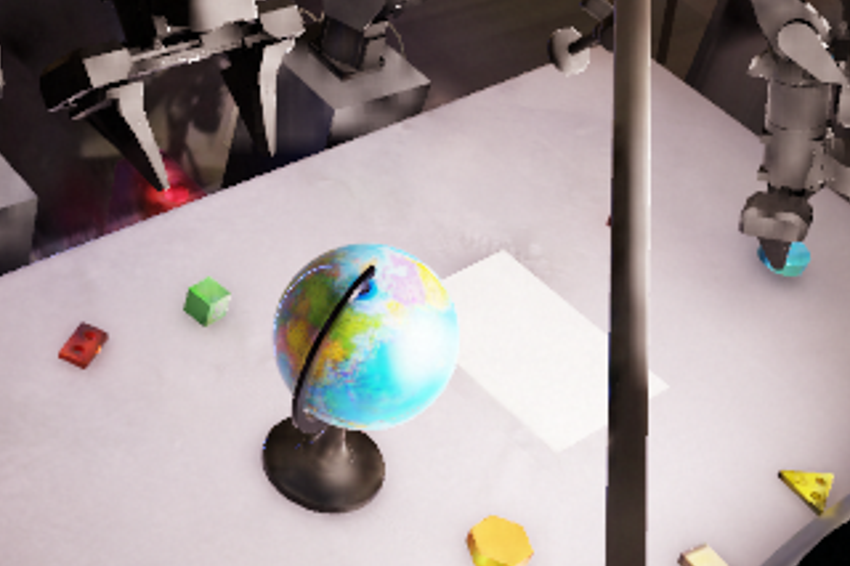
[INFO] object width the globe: 12.2 cm.
